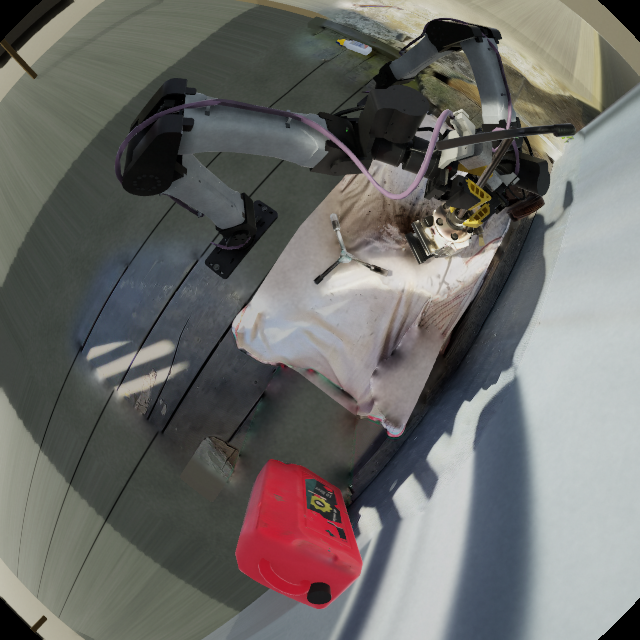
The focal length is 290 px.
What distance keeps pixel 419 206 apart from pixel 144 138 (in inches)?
24.92

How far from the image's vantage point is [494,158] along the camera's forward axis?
0.969 feet

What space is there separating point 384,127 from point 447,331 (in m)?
0.494

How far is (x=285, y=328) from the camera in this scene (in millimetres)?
636

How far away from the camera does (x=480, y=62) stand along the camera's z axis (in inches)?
13.02

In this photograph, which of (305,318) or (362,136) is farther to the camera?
(305,318)

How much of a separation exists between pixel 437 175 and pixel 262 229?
16.26 inches

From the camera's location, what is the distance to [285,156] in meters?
0.326

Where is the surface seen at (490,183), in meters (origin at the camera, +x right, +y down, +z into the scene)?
(0.295, -0.237, 0.408)

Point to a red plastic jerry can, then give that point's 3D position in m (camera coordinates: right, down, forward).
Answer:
(302,521), at (-0.028, 0.328, 0.397)

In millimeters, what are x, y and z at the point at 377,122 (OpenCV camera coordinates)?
(69, -236, 289)

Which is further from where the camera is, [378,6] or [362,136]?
[378,6]

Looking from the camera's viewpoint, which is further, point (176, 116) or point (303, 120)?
point (303, 120)

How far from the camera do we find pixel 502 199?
0.459 meters

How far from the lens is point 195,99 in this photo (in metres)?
0.228

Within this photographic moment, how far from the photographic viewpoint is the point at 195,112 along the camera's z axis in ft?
0.746

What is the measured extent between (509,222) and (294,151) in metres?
0.689

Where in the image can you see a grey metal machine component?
[448,230]

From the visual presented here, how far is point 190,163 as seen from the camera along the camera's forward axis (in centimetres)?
32.7
